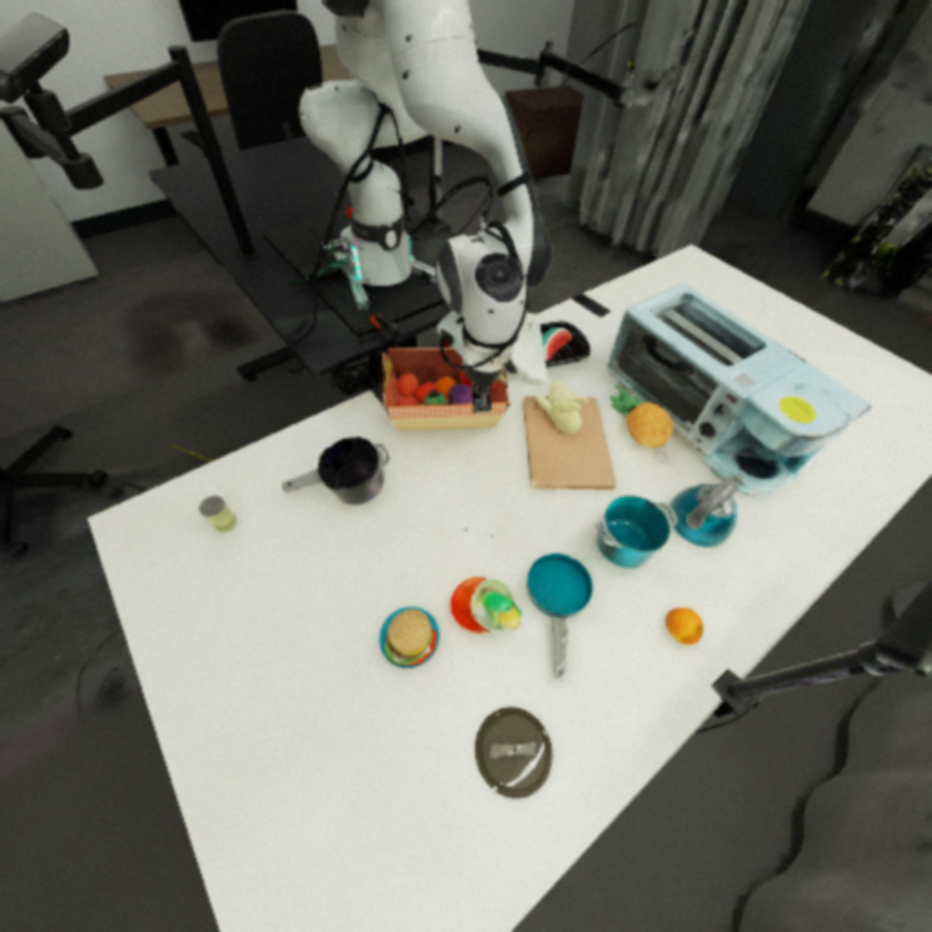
Measured from the camera, the toy hamburger at (414, 634) is 72 cm away.
The estimated width of the toy hamburger at (414, 634) is 9 cm.
Edge to edge, the teal pot at (619, 525) spans 14 cm.
